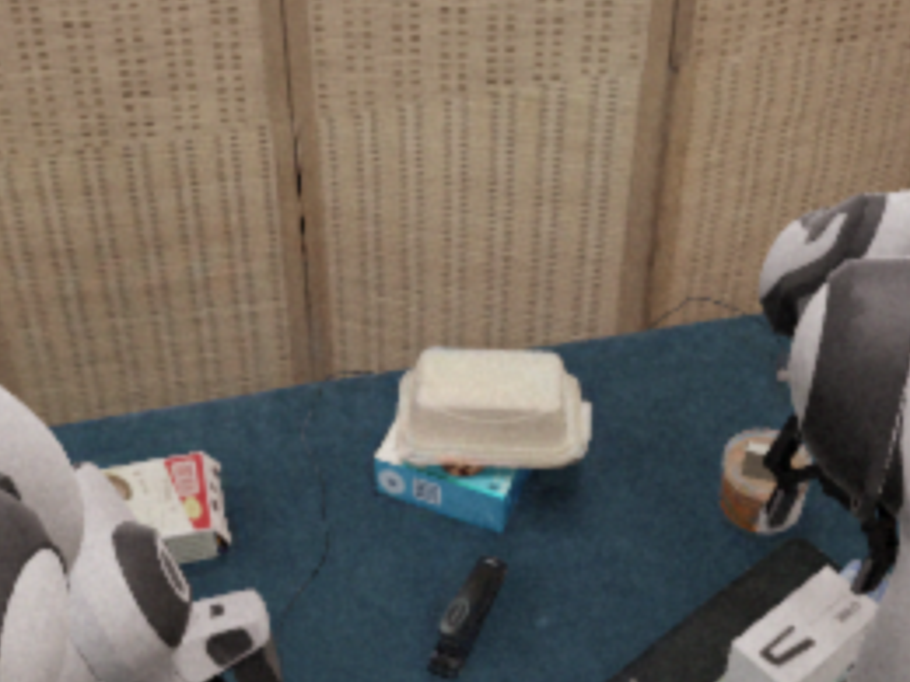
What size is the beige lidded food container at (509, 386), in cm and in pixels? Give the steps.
Physical span ≈ 19.4 cm
Edge pixels: (399, 404), (591, 411)
Span in pixels = √((591 - 399)² + (411 - 404)²) = 192 px
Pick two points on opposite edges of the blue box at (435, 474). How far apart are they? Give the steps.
Physical span ≈ 15.1 cm
Edge pixels: (374, 454), (517, 502)
Span in pixels = √((517 - 374)² + (502 - 454)²) = 151 px
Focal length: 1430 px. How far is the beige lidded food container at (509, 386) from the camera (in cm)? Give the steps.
Distance = focal length · physical span / span in pixels = 1430 · 19.4 / 192 = 144.5 cm
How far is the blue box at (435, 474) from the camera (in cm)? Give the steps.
Distance = focal length · physical span / span in pixels = 1430 · 15.1 / 151 = 143.0 cm
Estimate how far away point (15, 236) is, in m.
2.020
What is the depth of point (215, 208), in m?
2.023
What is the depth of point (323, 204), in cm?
203.5
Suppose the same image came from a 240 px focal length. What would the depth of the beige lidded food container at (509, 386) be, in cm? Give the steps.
Distance = focal length · physical span / span in pixels = 240 · 19.4 / 192 = 24.2 cm
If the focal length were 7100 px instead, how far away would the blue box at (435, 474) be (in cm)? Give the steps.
Distance = focal length · physical span / span in pixels = 7100 · 15.1 / 151 = 710.0 cm
